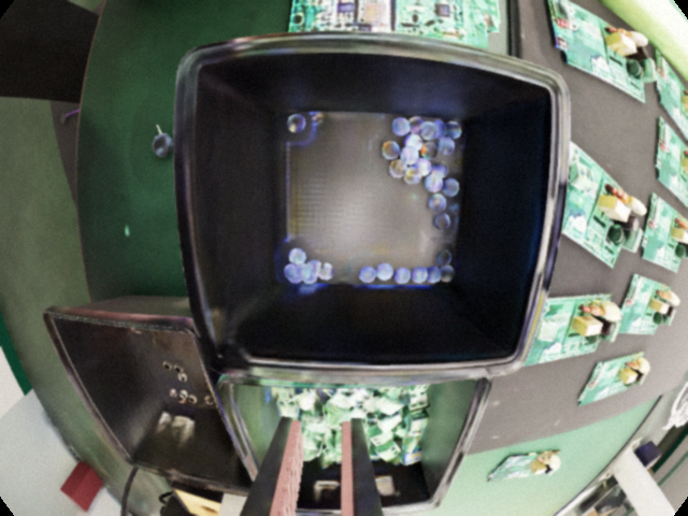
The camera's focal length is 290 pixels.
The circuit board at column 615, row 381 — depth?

Estimated at 157 mm.

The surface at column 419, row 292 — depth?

Estimated at 127 mm.

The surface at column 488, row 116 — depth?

Estimated at 94 mm.

